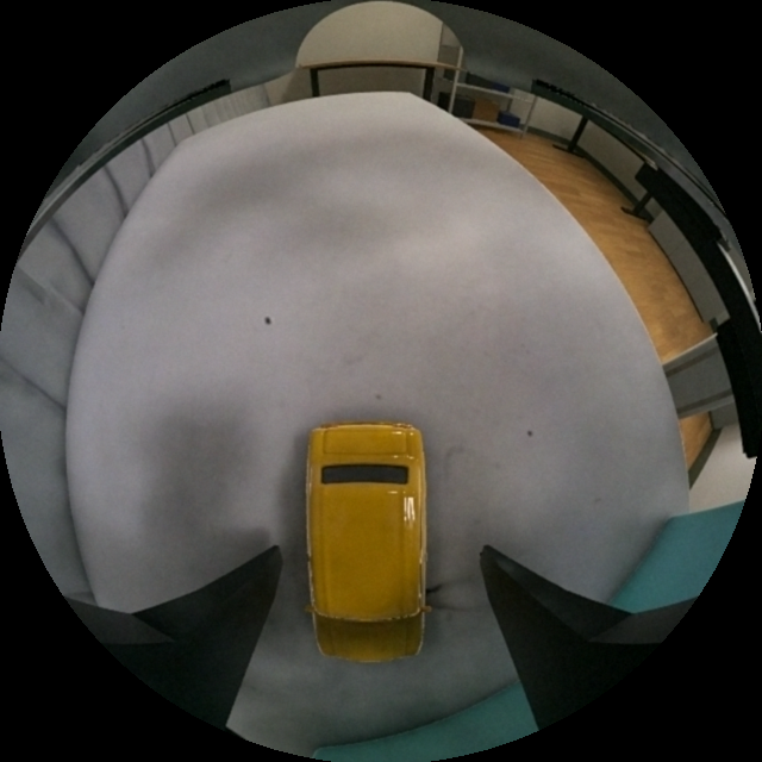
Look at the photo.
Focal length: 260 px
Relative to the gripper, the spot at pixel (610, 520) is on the right.
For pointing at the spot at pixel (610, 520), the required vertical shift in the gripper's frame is down.
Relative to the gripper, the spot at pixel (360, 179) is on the left.
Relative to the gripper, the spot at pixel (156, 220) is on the left.
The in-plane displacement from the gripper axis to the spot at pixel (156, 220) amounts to 231 mm to the left and 223 mm up.
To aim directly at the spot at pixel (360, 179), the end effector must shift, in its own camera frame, up.
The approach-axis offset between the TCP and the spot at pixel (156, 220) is 110 mm.
